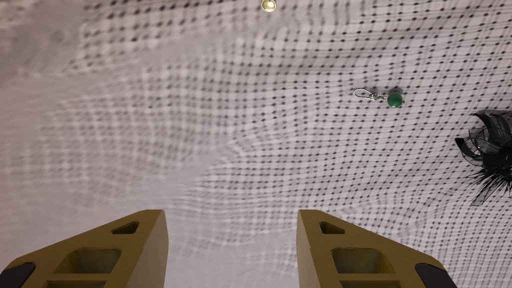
Q: Looking at the image, is the green bead earring at (393, 103) situated on the gripper's left or right?
A. left B. right
A: B
Q: To center the gripper on point (504, 167), go left or right?
A. left B. right
A: B
Q: What is the lateral distance, with direction, from the gripper tips to point (264, 1), in m?
A: right 0.011 m
Q: remaining fingertip advance to the green bead earring at (393, 103)?
A. 2.017 m B. 0.194 m C. 0.424 m D. 0.925 m
A: B
Q: how much further forward from fingertips to point (504, 167)
A. 0.336 m B. 0.181 m C. 0.097 m
A: B
